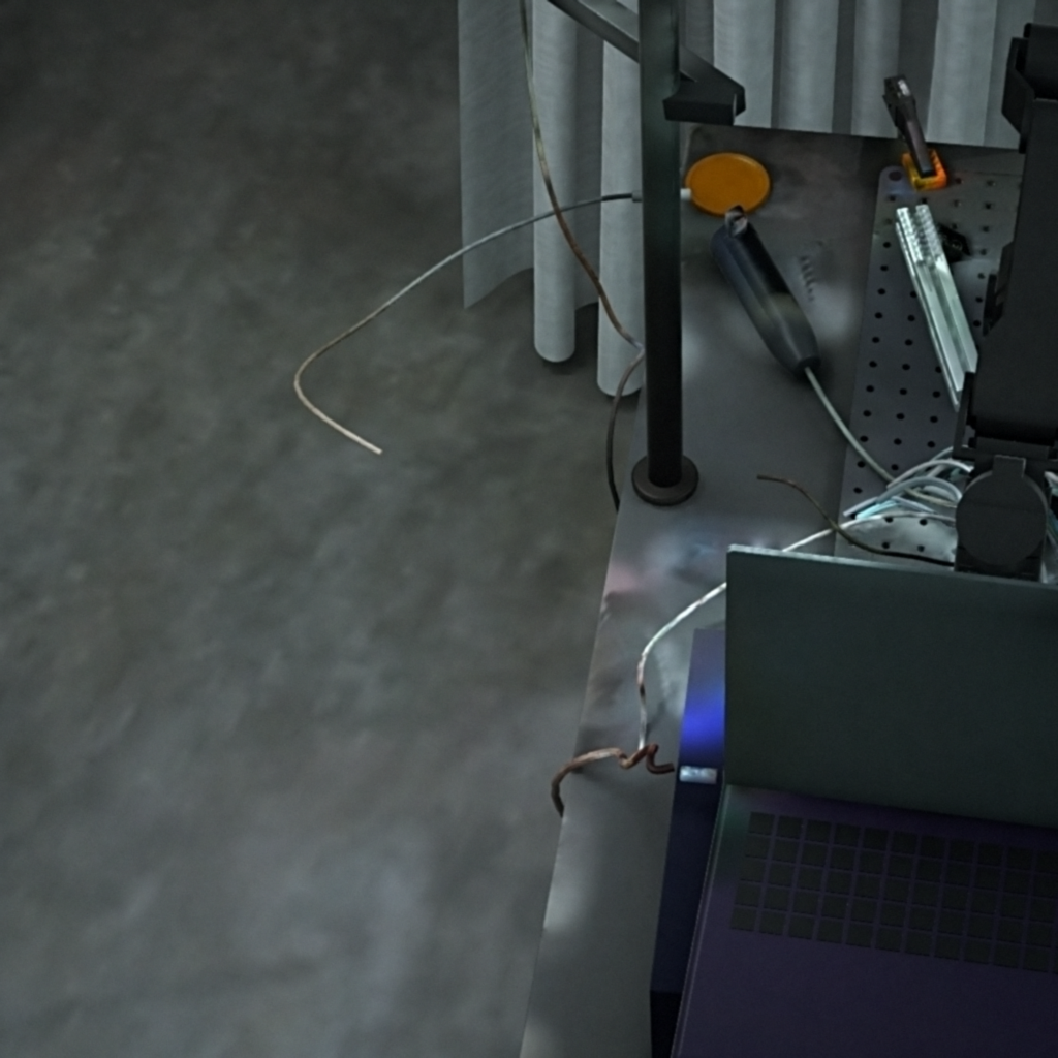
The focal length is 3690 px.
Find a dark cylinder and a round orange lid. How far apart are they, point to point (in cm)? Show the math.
Dark cylinder: pixel (742, 255), depth: about 289.8 cm
Round orange lid: pixel (723, 184), depth: about 299.4 cm
Offset in the image plane: about 6.6 cm
Depth offset = 299.4 - 289.8 = 9.6 cm
Straight-line distance = sqrt(offset in the image plane^2 + depth offset^2) = sqrt(6.6^2 + 9.6^2) = 11.6 cm
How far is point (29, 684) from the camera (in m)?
3.760
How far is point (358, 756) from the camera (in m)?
3.692
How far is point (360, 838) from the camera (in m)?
3.633
